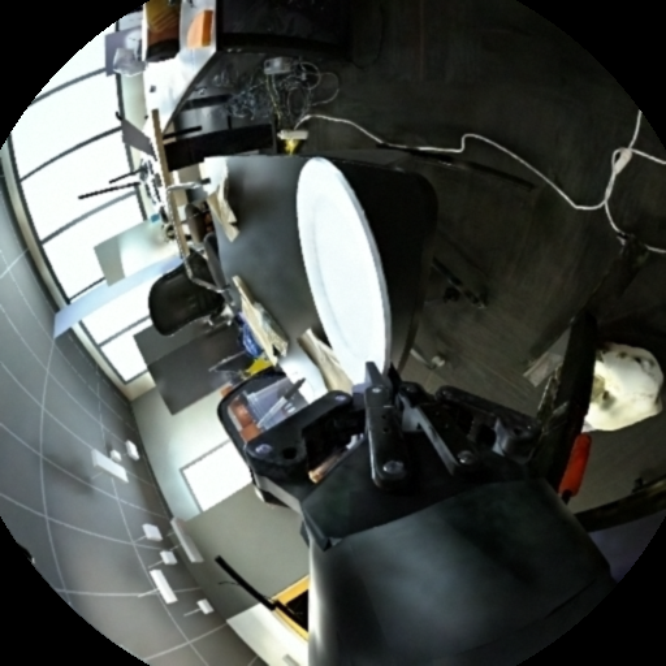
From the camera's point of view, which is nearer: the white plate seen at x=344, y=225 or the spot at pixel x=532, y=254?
white plate seen at x=344, y=225
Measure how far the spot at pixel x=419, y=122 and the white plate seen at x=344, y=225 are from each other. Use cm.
87.3
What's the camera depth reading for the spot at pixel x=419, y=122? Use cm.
66.3
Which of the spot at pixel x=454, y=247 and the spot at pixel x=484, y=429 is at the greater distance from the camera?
spot at pixel x=454, y=247
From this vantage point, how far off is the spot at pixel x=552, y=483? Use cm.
22.3
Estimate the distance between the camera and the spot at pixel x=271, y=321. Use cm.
47.6
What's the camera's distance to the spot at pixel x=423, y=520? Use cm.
3.7
